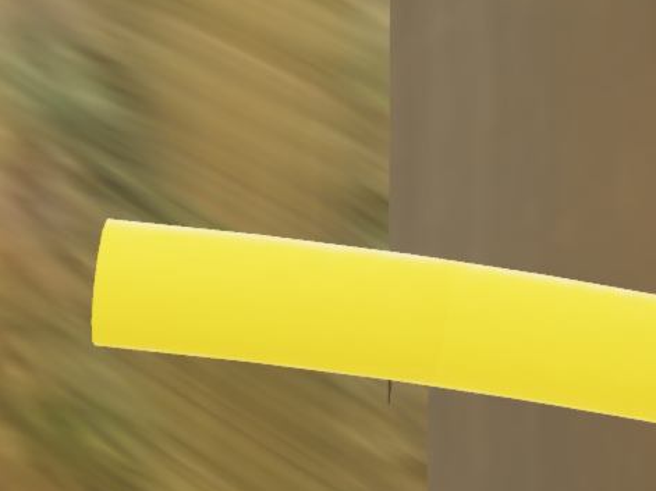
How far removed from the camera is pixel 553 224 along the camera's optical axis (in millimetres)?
772

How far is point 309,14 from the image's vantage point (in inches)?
28.43

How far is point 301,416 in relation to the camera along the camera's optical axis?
769 millimetres

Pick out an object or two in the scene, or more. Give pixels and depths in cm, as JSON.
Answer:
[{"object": "yellow hose", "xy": [412, 302], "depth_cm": 41.4}]

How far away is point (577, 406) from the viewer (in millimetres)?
424

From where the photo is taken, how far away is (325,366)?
16.47 inches

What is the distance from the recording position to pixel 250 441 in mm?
769

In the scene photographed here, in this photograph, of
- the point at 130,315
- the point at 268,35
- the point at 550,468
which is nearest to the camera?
the point at 130,315

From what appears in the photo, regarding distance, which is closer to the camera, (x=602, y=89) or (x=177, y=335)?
(x=177, y=335)

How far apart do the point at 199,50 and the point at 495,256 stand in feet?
0.330

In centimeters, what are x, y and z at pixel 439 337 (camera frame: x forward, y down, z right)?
(41.5, 1.3, 1.5)

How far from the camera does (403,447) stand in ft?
2.558

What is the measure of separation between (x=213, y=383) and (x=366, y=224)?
0.057 meters

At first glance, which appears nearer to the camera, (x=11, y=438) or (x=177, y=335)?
(x=177, y=335)

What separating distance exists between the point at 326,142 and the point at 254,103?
2.1 cm

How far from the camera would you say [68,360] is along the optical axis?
75.6 centimetres

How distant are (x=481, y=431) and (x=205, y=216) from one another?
0.335 feet

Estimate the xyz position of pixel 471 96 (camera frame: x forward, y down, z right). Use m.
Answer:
(0.748, -0.037, 0.036)
